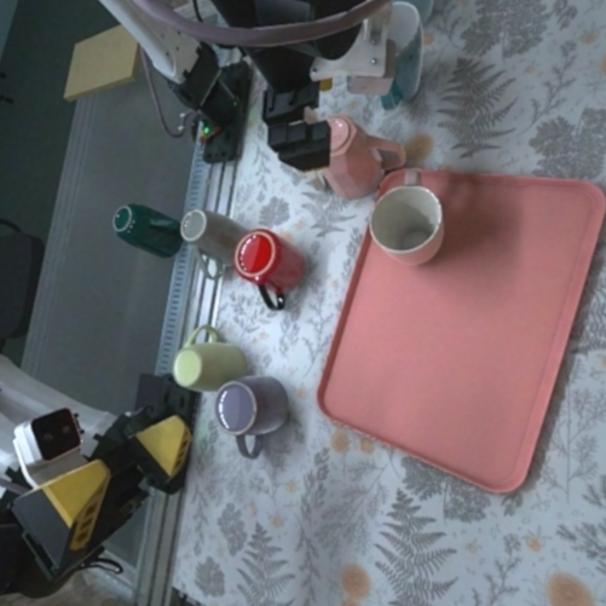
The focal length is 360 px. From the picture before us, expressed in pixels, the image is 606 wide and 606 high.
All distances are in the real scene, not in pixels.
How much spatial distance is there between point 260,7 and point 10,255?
1835 millimetres

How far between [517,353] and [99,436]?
1.822 ft

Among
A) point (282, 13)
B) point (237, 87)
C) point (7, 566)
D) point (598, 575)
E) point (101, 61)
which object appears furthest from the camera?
point (101, 61)

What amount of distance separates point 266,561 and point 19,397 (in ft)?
1.395

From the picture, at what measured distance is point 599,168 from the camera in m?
0.445

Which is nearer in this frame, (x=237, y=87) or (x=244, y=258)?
(x=244, y=258)

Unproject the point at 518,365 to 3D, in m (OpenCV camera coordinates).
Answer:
(0.256, 0.076, 0.442)

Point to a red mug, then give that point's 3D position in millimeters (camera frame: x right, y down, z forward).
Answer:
(269,250), at (-51, -75, 523)

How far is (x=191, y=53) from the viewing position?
0.538 meters

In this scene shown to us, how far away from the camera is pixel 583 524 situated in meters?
0.395

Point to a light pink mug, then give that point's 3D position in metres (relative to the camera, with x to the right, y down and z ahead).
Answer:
(416,242), at (0.155, -0.083, 0.506)

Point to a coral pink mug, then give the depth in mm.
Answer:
(357, 168), 496 mm

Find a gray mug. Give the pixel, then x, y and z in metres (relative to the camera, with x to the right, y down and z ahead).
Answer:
(206, 229), at (-0.153, -0.115, 0.558)

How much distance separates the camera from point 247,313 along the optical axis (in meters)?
0.620

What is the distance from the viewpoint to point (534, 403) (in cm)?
42.9

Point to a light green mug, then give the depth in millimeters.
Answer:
[200, 368], 515 millimeters

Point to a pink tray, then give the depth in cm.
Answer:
(459, 346), 47.2 cm

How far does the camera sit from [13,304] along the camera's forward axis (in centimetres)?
149.0

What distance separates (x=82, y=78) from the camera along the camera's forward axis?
0.940 meters

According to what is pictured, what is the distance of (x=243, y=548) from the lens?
55.1cm

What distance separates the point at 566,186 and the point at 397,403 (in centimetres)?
33.7

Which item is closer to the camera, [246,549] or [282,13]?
[282,13]

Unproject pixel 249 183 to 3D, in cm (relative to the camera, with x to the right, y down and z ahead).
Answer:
(-10.0, -22.0, 66.6)
